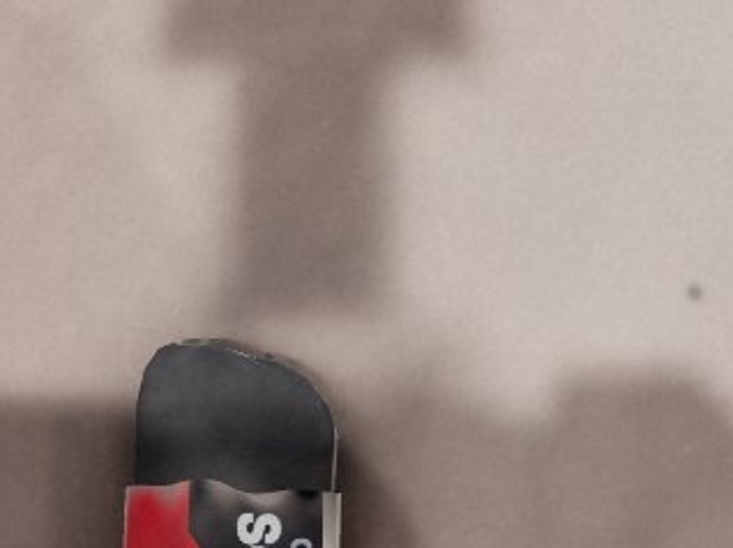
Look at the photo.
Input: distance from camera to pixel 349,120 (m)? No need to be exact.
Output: I'd estimate 0.10 metres.
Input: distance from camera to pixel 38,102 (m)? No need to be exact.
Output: I'd estimate 0.10 metres.
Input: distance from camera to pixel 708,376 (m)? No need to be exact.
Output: I'd estimate 0.09 metres.
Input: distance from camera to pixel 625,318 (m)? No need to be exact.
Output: I'd estimate 0.09 metres.
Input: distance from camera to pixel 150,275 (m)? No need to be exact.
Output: I'd estimate 0.09 metres.
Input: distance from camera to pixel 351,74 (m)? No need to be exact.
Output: I'd estimate 0.10 metres.
